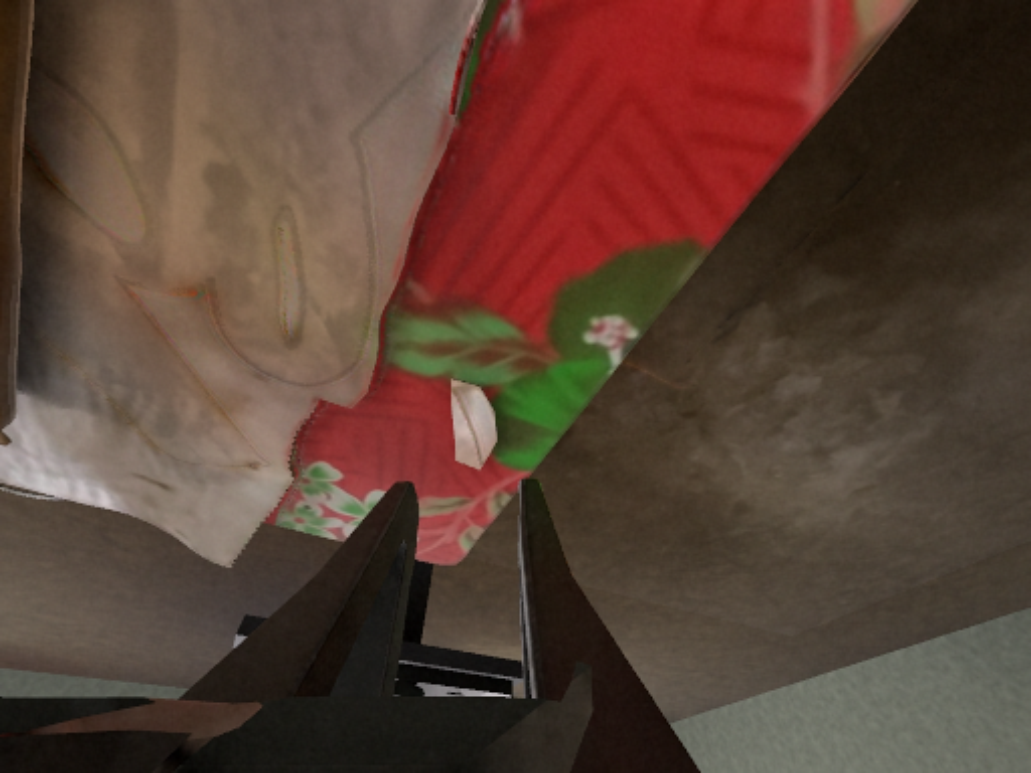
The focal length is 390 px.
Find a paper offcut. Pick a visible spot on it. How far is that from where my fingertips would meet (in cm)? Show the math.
Where the fingertips would meet: pixel (467, 493), depth ≈ 10.8 cm
Paper offcut: pixel (472, 405), depth ≈ 12.6 cm
Forward = object depth - fingertip depth = 12.6 - 10.8 = 1.8 cm
Right of the fingertips ≈ -0.1 cm
Down from the fingertips ≈ -2.3 cm
Distance = √(forward² + right² + down²) = √(1.8² + (-0.1)² + (-2.3)²) = 2.9 cm
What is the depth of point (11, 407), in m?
0.110
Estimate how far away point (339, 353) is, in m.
0.112
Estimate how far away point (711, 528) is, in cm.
77.4
